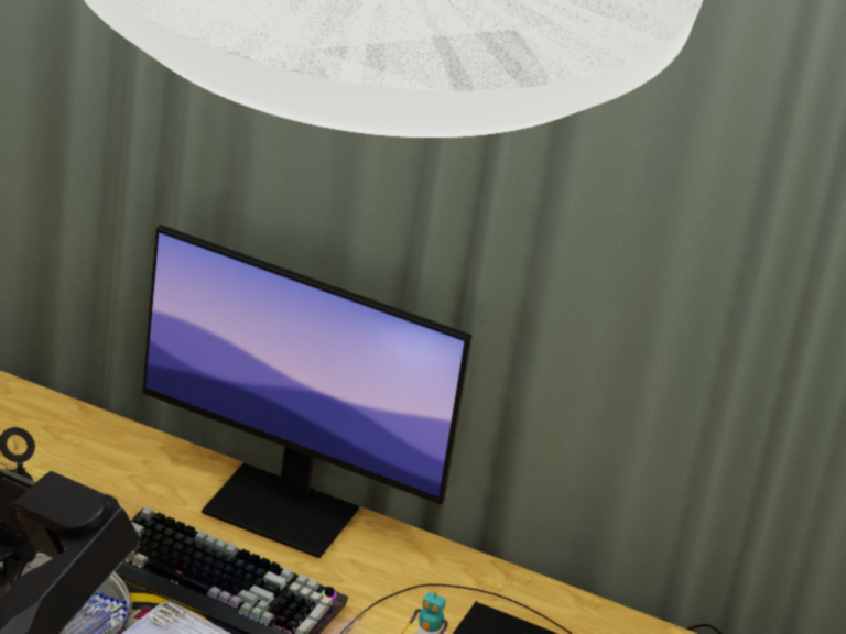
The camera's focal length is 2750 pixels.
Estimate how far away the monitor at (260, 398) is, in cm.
466.0
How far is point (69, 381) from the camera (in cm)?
482.3
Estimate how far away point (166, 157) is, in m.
4.54
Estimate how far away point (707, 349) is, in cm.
427.8
